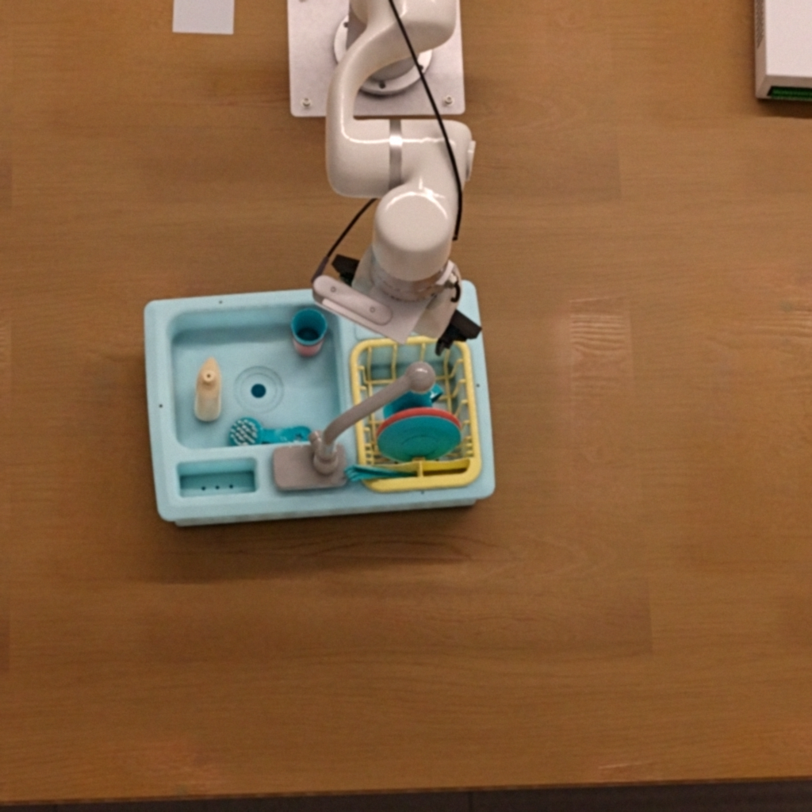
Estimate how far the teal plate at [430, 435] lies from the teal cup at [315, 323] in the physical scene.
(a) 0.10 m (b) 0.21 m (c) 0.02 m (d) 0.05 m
b
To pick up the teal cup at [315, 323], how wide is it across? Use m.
0.04 m
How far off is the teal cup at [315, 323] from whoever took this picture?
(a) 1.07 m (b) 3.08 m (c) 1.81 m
b
